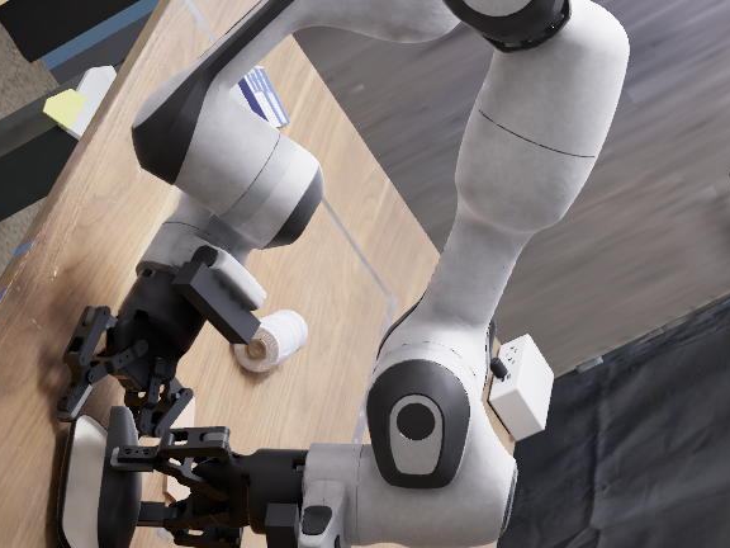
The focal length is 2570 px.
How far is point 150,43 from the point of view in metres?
2.821

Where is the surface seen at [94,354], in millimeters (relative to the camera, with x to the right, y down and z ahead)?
(-245, 73, 2331)

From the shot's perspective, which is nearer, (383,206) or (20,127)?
(383,206)

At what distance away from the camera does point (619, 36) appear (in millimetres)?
2063

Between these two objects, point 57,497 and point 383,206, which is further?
point 383,206

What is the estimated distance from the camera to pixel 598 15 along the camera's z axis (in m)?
2.060

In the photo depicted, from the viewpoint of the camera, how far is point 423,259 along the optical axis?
3254 mm

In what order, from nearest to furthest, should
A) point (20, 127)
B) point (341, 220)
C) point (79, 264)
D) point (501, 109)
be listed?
point (501, 109)
point (79, 264)
point (341, 220)
point (20, 127)

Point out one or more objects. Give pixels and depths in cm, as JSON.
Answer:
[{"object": "white cylinder", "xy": [274, 336], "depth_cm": 264.4}, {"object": "white power box", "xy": [507, 395], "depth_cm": 321.4}, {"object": "glasses case", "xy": [109, 502], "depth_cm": 219.2}]

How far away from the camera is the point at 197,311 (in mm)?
2347

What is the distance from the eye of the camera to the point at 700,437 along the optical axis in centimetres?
318.8

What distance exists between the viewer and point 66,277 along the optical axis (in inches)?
95.53

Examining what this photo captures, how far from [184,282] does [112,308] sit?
0.665ft

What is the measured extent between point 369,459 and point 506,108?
0.336 meters

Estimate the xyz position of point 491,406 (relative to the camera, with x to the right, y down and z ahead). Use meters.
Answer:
(0.158, 0.166, 3.228)

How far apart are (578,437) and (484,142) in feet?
4.274

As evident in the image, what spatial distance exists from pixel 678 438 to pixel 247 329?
3.338 ft

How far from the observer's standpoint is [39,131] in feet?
12.659
